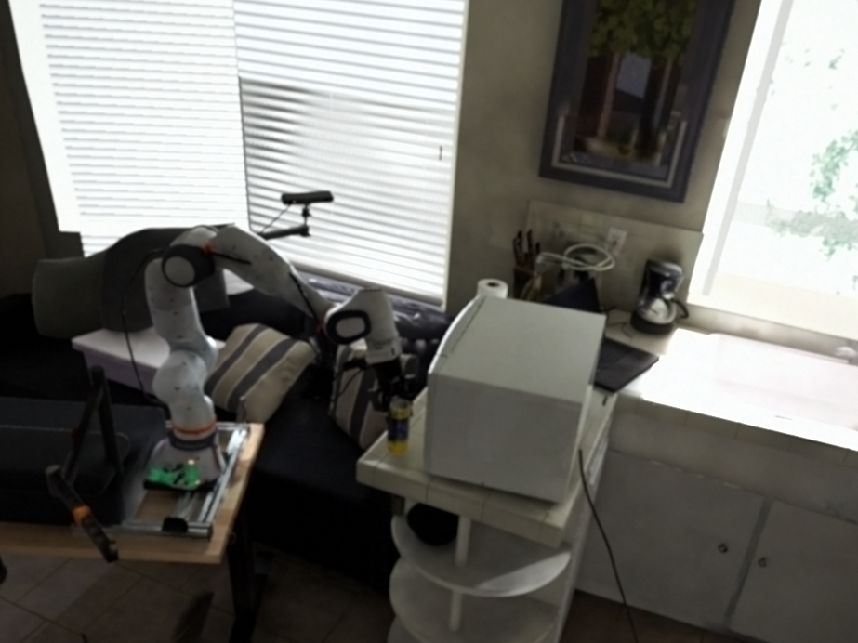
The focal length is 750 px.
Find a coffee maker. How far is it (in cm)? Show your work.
Position in the image: (653, 317)
Opposite edges: (654, 335), (674, 264)
Size in pixels = √((674 - 654)² + (335 - 264)²) = 74 px
Real size ≈ 26.2 cm
Distance from the camera = focal length × real size / size in pixels = 750 × 26.2 / 74 = 265.5 cm
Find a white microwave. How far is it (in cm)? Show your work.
Position in the image: (534, 423)
Opposite edges: (427, 374), (587, 410)
Size in pixels = √((587 - 427)² + (410 - 374)²) = 164 px
Real size ≈ 38.6 cm
Distance from the camera = focal length × real size / size in pixels = 750 × 38.6 / 164 = 176.5 cm
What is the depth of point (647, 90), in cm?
252.8
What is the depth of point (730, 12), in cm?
232.1
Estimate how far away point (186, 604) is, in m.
2.730
